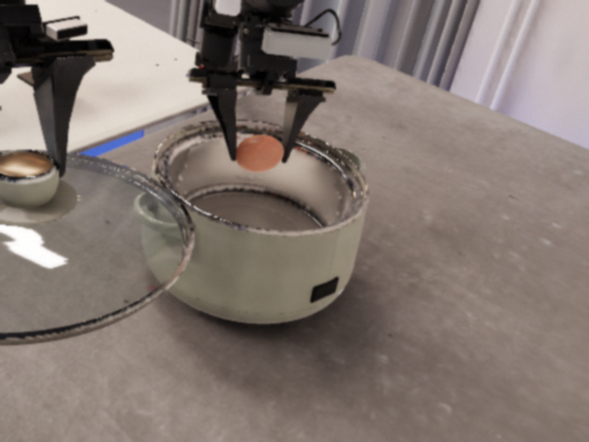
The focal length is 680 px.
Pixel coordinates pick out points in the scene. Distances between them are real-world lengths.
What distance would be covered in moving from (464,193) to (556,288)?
0.23 metres

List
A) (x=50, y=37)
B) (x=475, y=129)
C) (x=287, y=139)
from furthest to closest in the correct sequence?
(x=475, y=129) > (x=50, y=37) > (x=287, y=139)

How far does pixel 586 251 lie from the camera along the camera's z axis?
3.327ft

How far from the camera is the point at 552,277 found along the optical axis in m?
0.94

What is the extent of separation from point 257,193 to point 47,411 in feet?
1.25

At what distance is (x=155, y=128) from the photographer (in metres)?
2.67

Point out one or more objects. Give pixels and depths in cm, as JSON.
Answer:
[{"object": "brown egg", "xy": [262, 147], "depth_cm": 74.3}]

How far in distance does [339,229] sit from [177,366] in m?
0.21

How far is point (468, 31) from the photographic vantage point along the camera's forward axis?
6.732 feet

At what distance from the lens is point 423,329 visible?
0.79 m

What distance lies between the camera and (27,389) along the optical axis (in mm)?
612

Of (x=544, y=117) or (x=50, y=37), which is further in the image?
(x=544, y=117)

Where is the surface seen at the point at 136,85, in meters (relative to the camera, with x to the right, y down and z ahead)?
(-0.269, -0.230, 1.166)

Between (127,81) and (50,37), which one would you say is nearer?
(50,37)

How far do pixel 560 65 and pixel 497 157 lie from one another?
888mm

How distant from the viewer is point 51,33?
3.312 ft

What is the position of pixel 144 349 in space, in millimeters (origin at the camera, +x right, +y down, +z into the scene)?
(-149, 128, 680)

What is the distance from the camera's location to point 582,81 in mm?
1940
